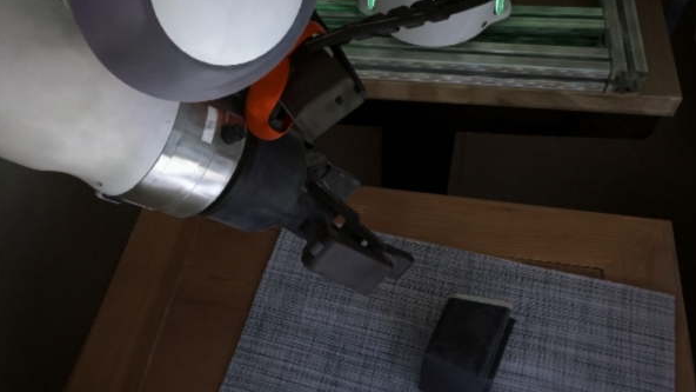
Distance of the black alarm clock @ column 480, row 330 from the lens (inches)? 24.7
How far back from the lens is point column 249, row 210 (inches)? 15.8
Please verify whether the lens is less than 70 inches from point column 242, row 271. Yes
